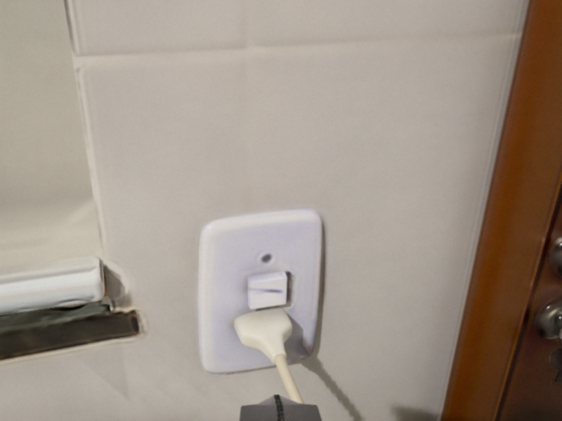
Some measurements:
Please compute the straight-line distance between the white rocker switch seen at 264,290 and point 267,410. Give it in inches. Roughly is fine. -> The distance is about 7 in.
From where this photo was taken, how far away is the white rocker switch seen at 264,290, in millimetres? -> Approximately 367 mm.
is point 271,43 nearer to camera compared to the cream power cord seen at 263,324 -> yes
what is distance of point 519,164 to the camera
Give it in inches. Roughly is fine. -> Around 15 in.
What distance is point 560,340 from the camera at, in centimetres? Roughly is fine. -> Depth: 51 cm.
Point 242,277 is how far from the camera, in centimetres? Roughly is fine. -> Looks like 37 cm.
